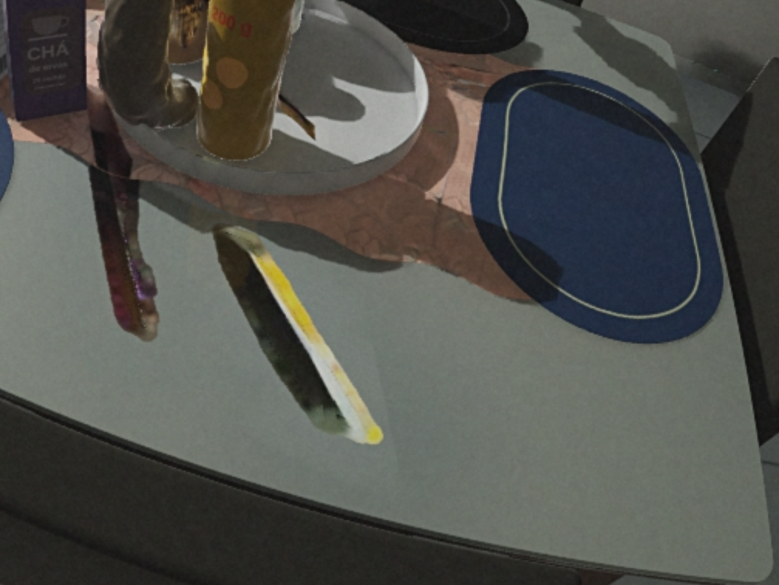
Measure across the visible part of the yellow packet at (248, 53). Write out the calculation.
Actual span ≈ 7.2 cm
Edges: (205, 46), (285, 59)
Apparent span = sqrt((285 - 205)^2 + (59 - 46)^2) = 81 px
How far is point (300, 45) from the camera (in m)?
0.845
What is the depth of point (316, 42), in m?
0.858
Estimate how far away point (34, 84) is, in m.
0.616
